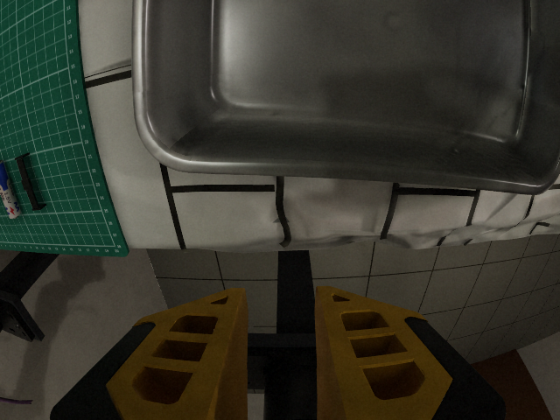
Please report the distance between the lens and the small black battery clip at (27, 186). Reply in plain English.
The small black battery clip at (27, 186) lies at roughly 14.9 cm from the camera.
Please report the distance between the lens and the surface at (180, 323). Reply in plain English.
The surface at (180, 323) lies at roughly 6.6 cm from the camera.
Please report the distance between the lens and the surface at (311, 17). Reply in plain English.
The surface at (311, 17) lies at roughly 11.8 cm from the camera.
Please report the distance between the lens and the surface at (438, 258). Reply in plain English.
The surface at (438, 258) lies at roughly 116.1 cm from the camera.
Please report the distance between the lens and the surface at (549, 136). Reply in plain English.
The surface at (549, 136) lies at roughly 11.2 cm from the camera.
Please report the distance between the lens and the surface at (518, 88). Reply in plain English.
The surface at (518, 88) lies at roughly 12.6 cm from the camera.
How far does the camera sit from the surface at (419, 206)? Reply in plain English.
Looking through the camera, the surface at (419, 206) is about 16.5 cm away.
